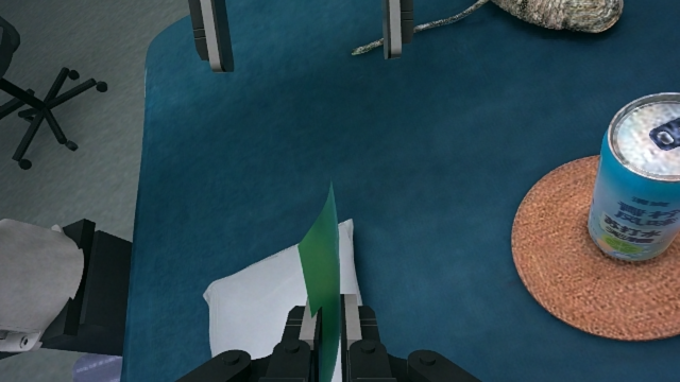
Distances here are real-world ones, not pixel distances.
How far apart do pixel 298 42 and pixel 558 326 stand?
49.5 cm

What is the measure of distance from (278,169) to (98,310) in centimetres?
33.4

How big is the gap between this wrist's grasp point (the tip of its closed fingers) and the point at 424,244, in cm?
25.5

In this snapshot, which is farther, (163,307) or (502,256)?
(163,307)

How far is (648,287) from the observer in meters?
0.319

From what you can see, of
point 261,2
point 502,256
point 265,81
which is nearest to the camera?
point 502,256

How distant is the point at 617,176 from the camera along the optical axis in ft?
0.765

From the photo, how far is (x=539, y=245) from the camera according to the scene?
0.363m

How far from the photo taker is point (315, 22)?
24.67 inches

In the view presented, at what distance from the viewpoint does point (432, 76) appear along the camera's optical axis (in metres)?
0.494

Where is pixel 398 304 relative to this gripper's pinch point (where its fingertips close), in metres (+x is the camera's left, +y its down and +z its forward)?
(-0.059, 0.053, 0.226)

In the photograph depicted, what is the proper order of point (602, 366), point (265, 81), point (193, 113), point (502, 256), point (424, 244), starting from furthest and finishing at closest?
point (193, 113)
point (265, 81)
point (424, 244)
point (502, 256)
point (602, 366)

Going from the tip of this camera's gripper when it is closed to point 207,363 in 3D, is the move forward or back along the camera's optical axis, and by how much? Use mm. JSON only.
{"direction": "back", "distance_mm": 46}

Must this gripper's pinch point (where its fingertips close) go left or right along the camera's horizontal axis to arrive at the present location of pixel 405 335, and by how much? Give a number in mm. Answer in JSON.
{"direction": "right", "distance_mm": 63}

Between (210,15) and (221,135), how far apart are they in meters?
0.420

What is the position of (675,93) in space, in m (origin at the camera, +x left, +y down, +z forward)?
(-0.181, -0.052, 0.227)

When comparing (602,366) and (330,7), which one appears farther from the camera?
(330,7)

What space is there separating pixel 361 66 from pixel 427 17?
0.336ft

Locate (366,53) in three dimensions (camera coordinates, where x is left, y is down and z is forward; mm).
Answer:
(-34, -181, 556)

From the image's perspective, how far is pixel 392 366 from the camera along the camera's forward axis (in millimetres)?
135

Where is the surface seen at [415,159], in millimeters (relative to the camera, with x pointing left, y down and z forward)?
(-82, -34, 458)

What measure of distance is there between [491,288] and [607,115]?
195mm

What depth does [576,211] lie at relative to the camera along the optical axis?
1.187 feet

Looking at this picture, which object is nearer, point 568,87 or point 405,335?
point 405,335

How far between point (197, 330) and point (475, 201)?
0.340 metres

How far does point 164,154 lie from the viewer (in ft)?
2.125

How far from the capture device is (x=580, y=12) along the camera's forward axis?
1.345ft
